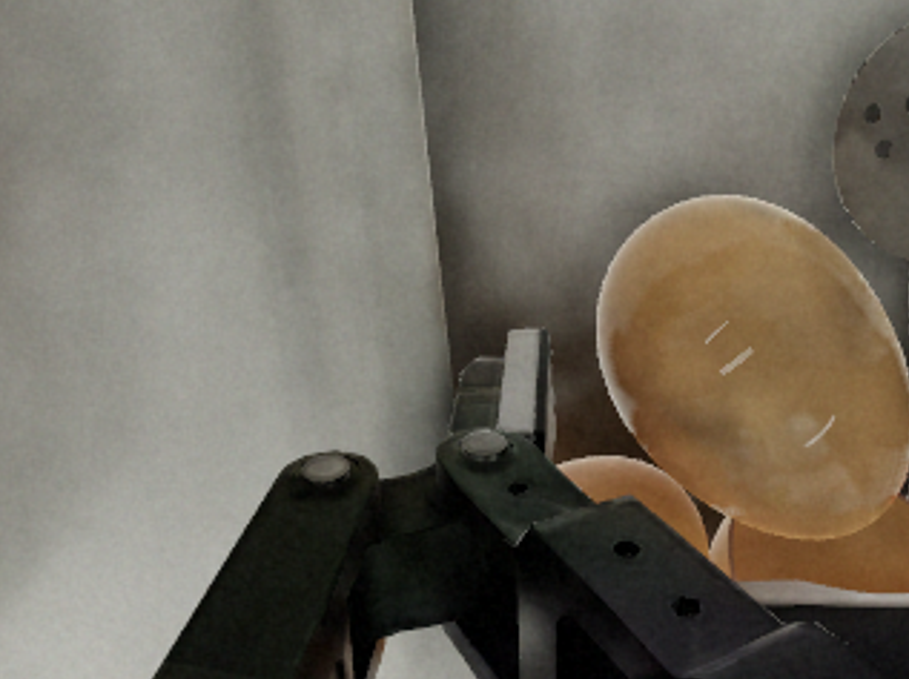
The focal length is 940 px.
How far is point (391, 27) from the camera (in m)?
0.126
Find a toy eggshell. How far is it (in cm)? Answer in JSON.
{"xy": [701, 322], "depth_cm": 13.6}
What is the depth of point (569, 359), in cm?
17.7
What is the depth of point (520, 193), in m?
0.167
